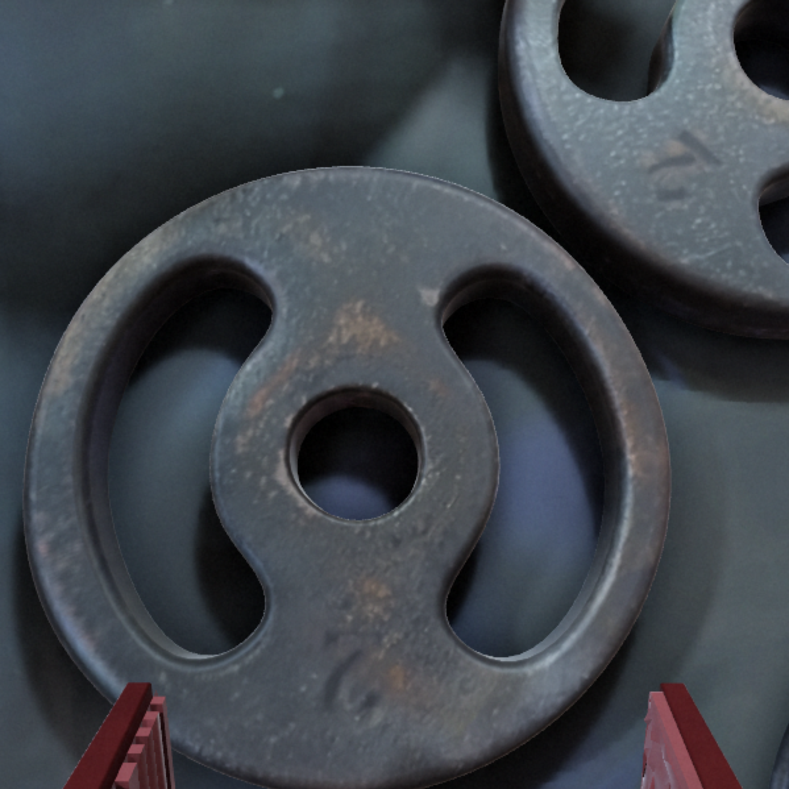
- TCP advance needed to reach the grey weight plate at (344,303): 8 cm.
- fingertip distance (the spot at pixel (106,146)): 18 cm.
- end effector aim correction toward the grey weight plate at (344,303): Left 2 cm, then up 6 cm.
- the spot at pixel (747,738) horizontal side vs hand: Right.
- the spot at pixel (27,177) offset from fingertips: Left 10 cm, then up 8 cm, then forward 12 cm.
- the spot at pixel (747,738) offset from the jaw tips along pointing direction: 6 cm.
